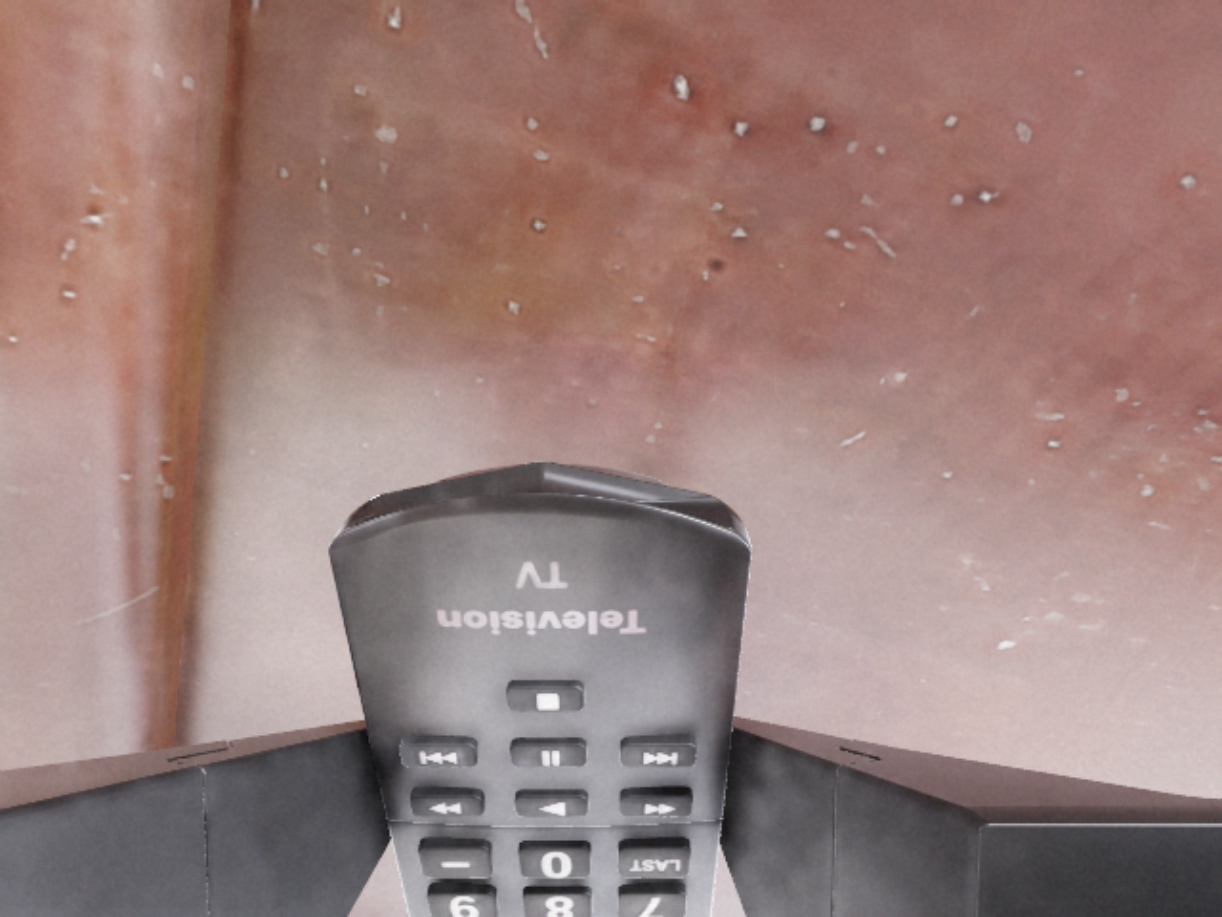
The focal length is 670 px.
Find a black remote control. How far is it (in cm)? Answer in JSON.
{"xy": [543, 757], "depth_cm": 8.8}
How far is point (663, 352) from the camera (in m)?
0.13
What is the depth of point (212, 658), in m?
0.16
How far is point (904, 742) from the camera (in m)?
0.17
